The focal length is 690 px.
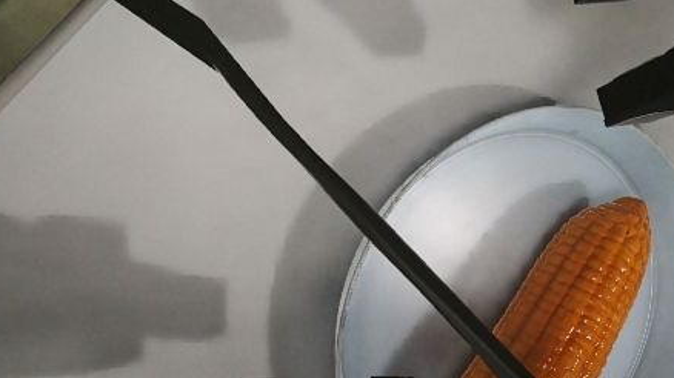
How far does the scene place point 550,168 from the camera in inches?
11.22

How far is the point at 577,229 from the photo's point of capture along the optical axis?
26.8cm

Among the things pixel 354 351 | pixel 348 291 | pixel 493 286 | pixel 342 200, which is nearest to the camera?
pixel 342 200

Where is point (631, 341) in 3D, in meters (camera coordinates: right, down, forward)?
(0.136, 0.071, 0.320)

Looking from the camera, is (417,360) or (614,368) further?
(614,368)

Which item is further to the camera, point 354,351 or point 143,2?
point 354,351

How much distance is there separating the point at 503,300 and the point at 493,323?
0.035 feet

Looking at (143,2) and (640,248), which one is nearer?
(143,2)

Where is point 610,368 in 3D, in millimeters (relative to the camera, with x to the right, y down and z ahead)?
(125, 82, 318)

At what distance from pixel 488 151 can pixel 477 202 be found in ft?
0.067

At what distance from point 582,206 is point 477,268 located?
0.056 m

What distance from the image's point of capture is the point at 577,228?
268 millimetres

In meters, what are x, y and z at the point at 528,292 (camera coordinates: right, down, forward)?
(0.074, 0.040, 0.267)

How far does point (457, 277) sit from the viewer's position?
0.276 metres

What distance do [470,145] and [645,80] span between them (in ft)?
0.268

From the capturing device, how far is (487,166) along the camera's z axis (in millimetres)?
273

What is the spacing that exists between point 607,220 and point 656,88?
8.4 cm

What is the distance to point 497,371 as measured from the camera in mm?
97

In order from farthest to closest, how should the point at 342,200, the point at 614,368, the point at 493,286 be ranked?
1. the point at 614,368
2. the point at 493,286
3. the point at 342,200

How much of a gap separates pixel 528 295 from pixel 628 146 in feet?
0.252

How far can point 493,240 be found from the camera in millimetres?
280

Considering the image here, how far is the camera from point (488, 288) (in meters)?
0.283

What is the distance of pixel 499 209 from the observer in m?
0.278
